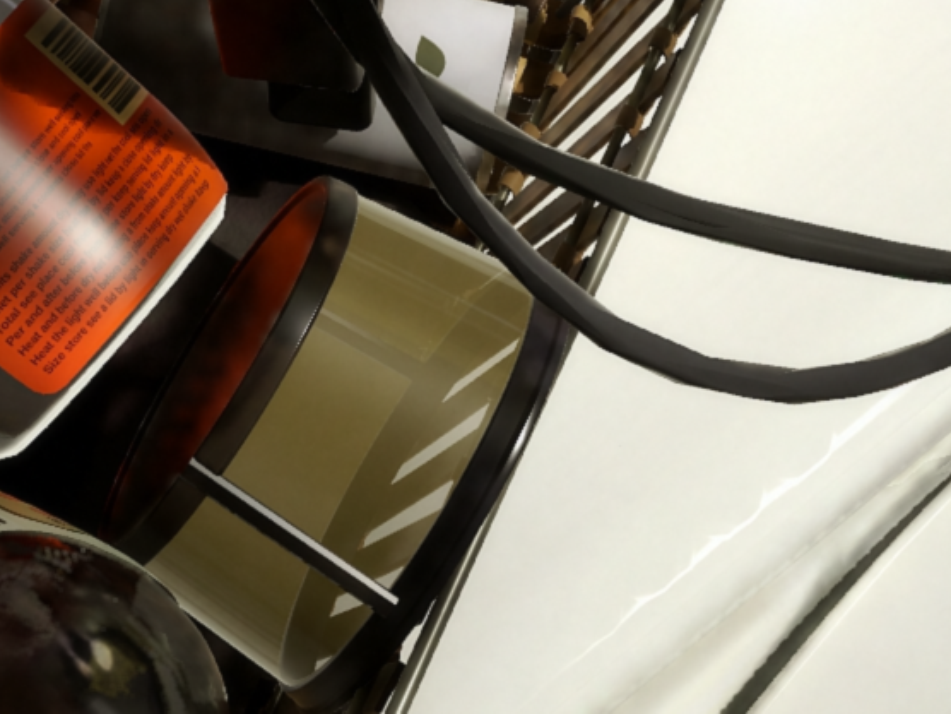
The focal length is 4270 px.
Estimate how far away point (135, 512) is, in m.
0.787
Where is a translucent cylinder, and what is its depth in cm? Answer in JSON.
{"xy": [373, 444], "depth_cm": 76.3}
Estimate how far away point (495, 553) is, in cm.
88.3
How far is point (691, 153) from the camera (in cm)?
93.3
